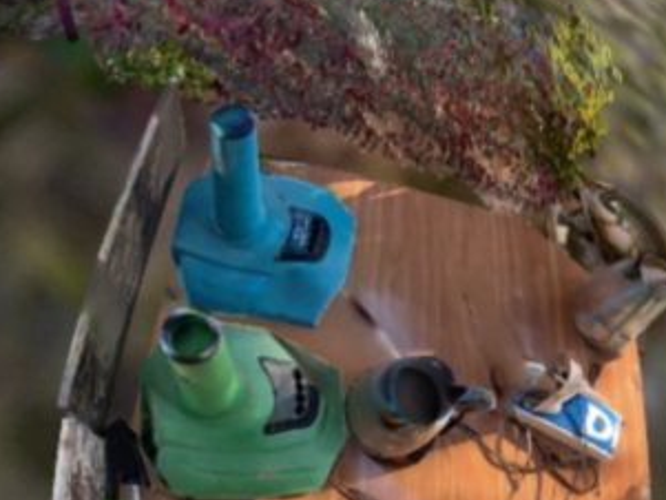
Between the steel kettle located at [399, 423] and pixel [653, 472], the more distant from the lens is pixel [653, 472].
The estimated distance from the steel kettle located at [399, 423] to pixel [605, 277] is 61.7cm.
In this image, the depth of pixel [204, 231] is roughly 103.8cm.
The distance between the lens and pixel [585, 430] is 97.5cm.
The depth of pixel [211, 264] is 100.9cm.
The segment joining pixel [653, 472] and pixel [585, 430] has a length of 95.8cm.
